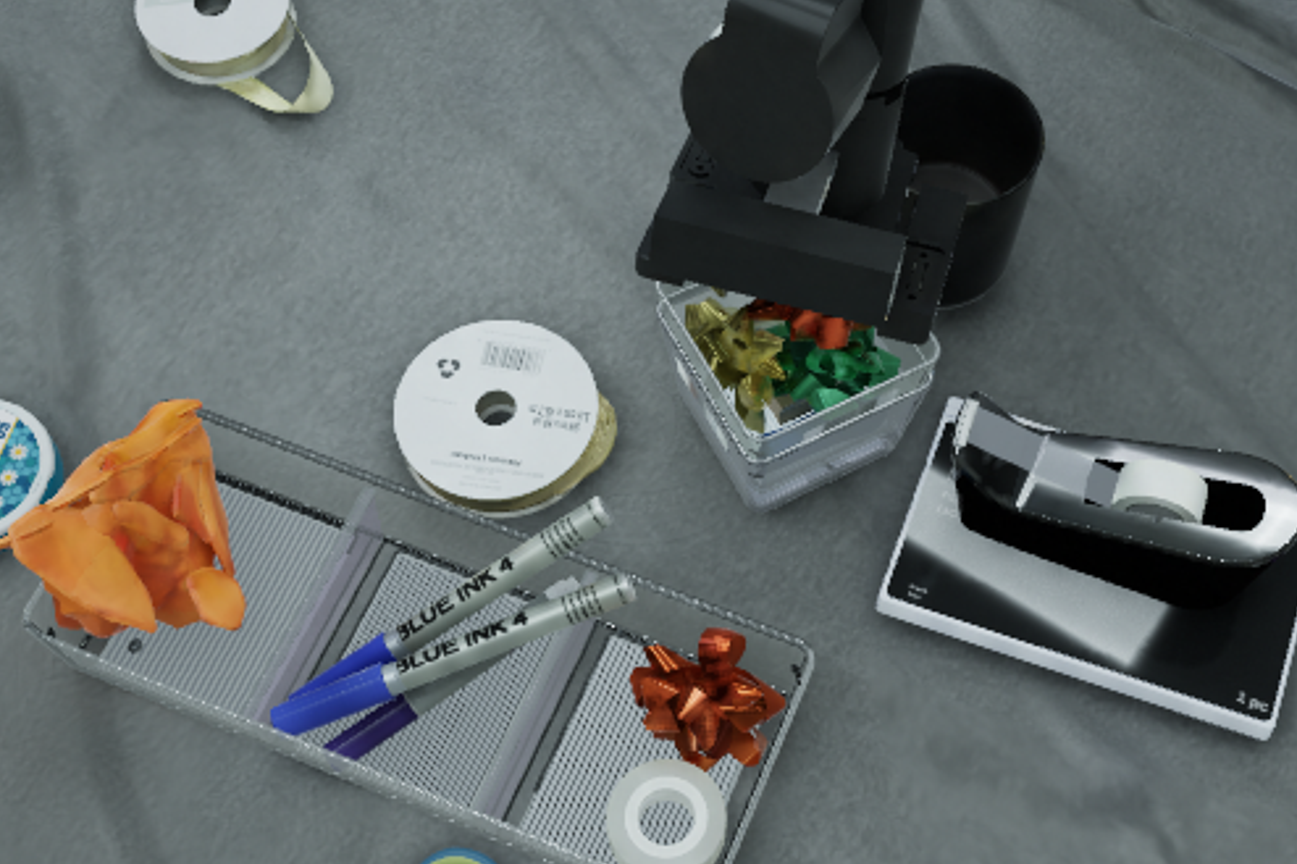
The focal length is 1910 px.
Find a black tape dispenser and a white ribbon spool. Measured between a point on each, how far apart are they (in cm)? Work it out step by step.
Black tape dispenser: pixel (1041, 497), depth ≈ 87.4 cm
White ribbon spool: pixel (442, 439), depth ≈ 92.4 cm
Offset in the image plane ≈ 28.3 cm
Depth offset = 92.4 - 87.4 = 5.0 cm
Straight-line distance = sqrt(offset in the image plane^2 + depth offset^2) = sqrt(28.3^2 + 5.0^2) = 28.7 cm
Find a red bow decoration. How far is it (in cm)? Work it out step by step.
Pixel: (673, 691)
Edges: (643, 723), (769, 685)
Span in the image = sqrt((769 - 643)^2 + (723 - 685)^2) = 132 px
Actual span ≈ 6.0 cm
Distance = focal length * actual span / span in the image = 1910 * 6.0 / 132 = 86.8 cm
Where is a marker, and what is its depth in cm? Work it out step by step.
Pixel: (565, 539)
Edges: (388, 651), (608, 506)
Span in the image = sqrt((608 - 388)^2 + (651 - 506)^2) = 263 px
Actual span ≈ 12.0 cm
Distance = focal length * actual span / span in the image = 1910 * 12.0 / 263 = 87.1 cm
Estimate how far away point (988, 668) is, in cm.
90.0
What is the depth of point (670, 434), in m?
0.952
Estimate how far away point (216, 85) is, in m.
1.039
